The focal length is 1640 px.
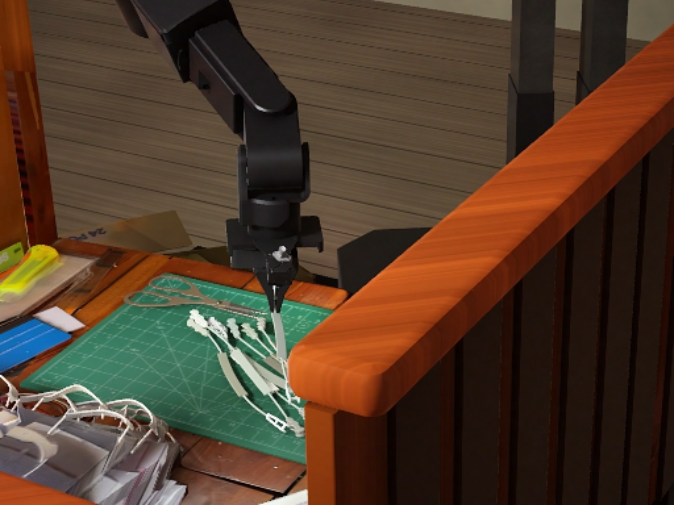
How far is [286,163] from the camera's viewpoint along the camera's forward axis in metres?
1.704

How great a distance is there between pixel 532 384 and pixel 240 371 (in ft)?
2.003

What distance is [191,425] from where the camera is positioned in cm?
172.8

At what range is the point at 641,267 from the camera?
146.7 cm

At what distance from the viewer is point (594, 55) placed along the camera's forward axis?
2.142 meters

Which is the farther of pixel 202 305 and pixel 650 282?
pixel 202 305

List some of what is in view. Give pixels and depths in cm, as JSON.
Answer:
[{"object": "blue squeegee", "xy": [16, 345], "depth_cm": 187.7}]

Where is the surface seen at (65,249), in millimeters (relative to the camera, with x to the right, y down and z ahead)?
(-351, -4, 2118)

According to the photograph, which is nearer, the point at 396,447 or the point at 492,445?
the point at 396,447

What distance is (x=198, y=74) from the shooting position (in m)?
1.816

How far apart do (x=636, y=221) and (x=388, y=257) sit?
111.3cm

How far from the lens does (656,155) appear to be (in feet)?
4.714

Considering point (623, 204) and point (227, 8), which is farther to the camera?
point (227, 8)

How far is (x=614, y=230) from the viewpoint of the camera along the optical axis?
1376 millimetres

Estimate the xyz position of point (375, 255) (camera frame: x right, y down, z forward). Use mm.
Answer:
(60, 5, 2528)

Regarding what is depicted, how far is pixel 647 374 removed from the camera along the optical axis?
1.551 m

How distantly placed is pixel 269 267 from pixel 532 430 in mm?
455

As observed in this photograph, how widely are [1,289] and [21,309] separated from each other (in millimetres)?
40
